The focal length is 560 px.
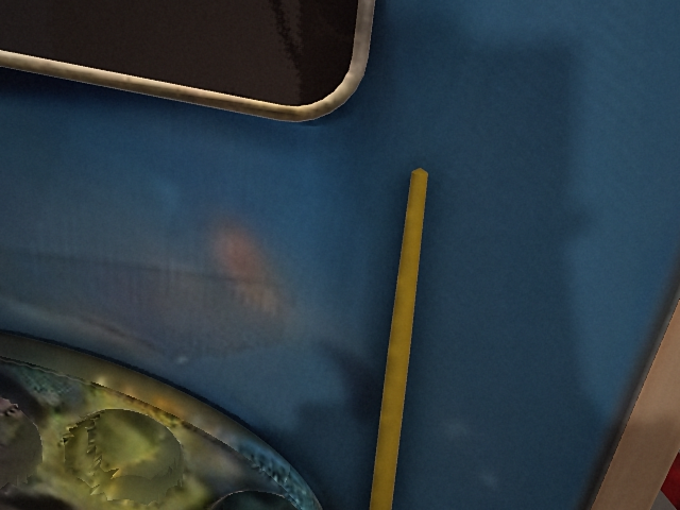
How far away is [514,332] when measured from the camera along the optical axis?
12.7 cm

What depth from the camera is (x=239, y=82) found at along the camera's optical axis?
94 millimetres

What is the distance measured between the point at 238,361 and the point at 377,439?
0.126 ft

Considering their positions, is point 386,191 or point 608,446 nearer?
point 386,191

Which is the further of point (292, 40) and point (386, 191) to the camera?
point (386, 191)

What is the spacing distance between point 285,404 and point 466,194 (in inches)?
2.60

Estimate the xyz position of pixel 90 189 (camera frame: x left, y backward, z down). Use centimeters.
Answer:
(5.1, -11.6, -1.3)

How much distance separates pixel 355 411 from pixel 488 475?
3.9cm

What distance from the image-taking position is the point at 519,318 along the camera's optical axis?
0.412 feet

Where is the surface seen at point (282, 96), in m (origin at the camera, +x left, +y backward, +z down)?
(0.010, -0.094, -0.027)

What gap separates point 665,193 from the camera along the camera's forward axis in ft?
0.371

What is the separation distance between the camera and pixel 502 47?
0.103 m

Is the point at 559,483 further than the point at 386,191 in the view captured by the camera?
Yes

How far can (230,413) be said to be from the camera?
0.138 m

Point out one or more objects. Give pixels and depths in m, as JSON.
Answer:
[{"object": "yellow handled paintbrush", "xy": [415, 198], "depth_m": 0.110}]

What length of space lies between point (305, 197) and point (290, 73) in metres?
0.029

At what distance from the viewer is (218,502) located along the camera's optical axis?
0.141 metres

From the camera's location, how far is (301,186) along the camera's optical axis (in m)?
0.114
